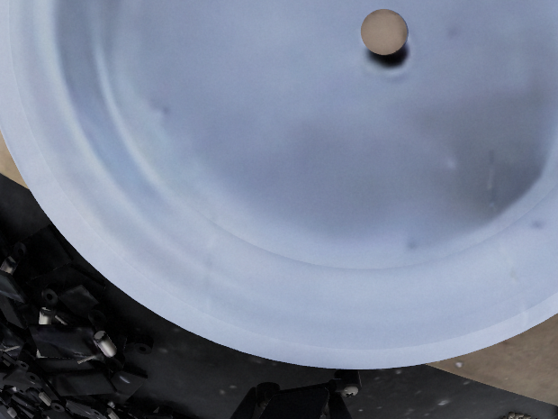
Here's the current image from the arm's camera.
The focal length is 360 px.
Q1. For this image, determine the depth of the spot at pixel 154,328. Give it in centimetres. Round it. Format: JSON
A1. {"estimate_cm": 15}

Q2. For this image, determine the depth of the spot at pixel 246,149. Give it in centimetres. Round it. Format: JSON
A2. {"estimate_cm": 9}

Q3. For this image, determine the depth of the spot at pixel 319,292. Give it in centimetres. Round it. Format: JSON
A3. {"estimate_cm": 10}

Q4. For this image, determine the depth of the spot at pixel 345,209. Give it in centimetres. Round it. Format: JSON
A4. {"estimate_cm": 10}

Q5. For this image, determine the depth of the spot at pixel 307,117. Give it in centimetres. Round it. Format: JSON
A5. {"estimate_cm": 9}

